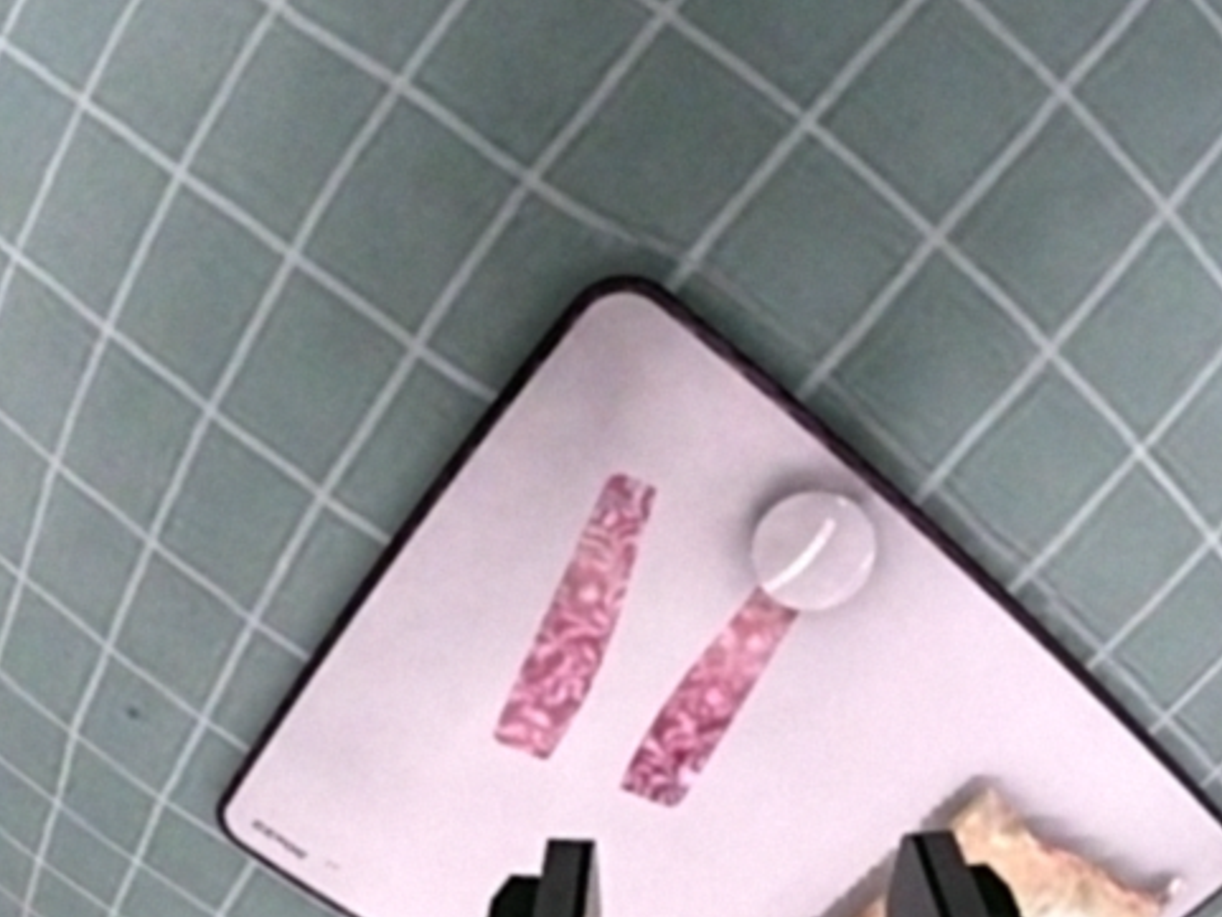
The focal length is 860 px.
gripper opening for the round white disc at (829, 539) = 2.9 cm.
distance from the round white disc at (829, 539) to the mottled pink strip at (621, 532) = 4.9 cm.
